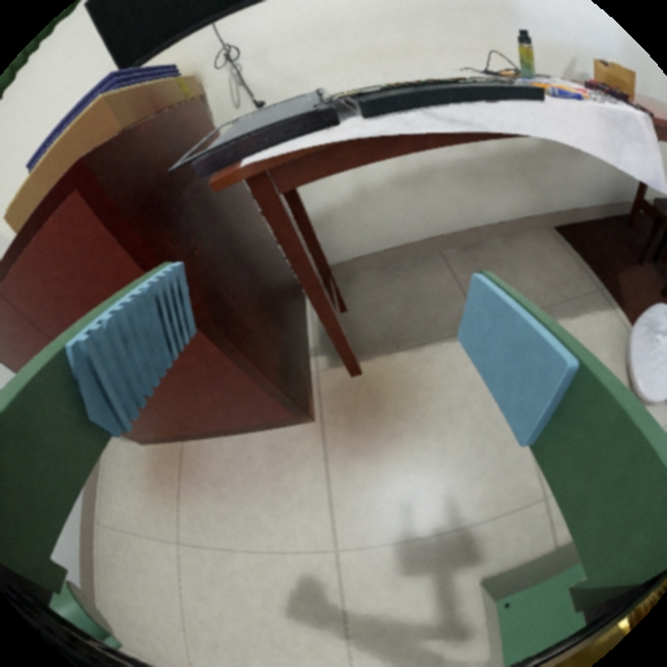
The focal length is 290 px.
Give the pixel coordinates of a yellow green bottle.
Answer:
(526, 69)

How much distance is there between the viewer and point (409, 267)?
117.4 cm

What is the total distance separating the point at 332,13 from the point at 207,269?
2.611 feet

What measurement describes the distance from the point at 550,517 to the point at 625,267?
112.4 centimetres

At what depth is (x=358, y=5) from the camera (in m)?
0.426

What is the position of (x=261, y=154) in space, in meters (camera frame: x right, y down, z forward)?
(-0.106, -0.264, 0.362)

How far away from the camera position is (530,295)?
920 mm

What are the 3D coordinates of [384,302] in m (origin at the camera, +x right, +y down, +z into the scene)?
(0.199, -0.118, 1.105)

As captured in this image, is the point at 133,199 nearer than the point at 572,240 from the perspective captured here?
Yes

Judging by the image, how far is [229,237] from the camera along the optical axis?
63.4 centimetres

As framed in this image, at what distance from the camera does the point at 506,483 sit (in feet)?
2.034

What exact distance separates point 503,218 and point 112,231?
4.424 ft

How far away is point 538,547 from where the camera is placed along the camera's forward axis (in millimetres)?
480

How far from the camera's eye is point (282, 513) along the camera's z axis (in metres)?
0.754

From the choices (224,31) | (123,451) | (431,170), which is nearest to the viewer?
(224,31)

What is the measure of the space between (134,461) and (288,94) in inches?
60.51

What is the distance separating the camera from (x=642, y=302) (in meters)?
0.702

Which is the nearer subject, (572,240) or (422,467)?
(422,467)
